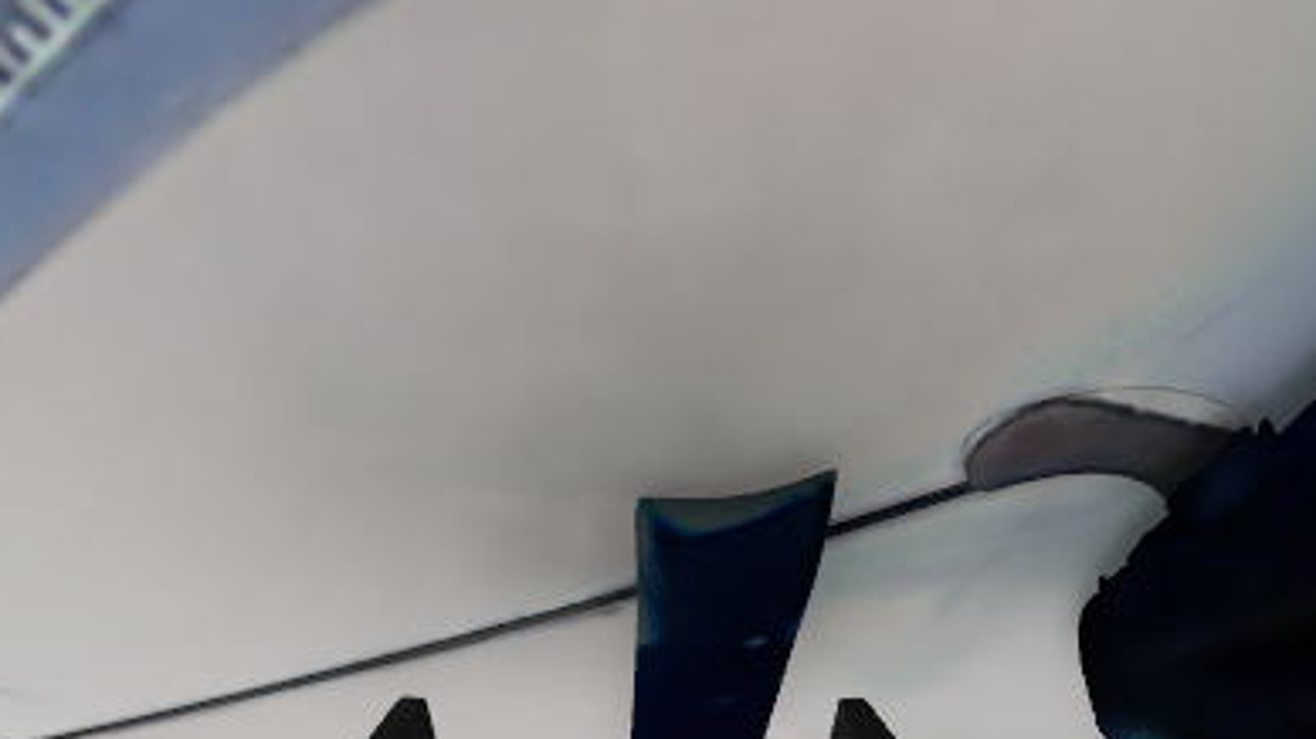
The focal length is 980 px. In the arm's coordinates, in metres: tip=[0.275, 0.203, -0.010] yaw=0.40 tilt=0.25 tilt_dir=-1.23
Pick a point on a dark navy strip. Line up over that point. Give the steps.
Dark navy strip: pixel (693, 618)
Where the gripper would land: (634, 581)
Error right in the picture ≈ 0.008 m
Error up in the picture ≈ -0.001 m
Picture right, in the arm's axes = (cos(yaw), sin(yaw)) = (cos(0.40), sin(0.40)) = (0.921, 0.389)
Picture up, in the arm's axes = (-sin(yaw), cos(yaw)) = (-0.389, 0.921)
Move = error right · picture right + error up · picture up = 0.008 · (0.921, 0.389) + (-0.001) · (-0.389, 0.921) = (0.008, 0.002) m
New position = tip + move = (0.275, 0.203) + (0.008, 0.002) = (0.283, 0.205) m
Distance to move = √(0.008² + 0.002²) = 0.008 m
Lined up already (within 0.02 m)? 0.008 < 0.02, so yes
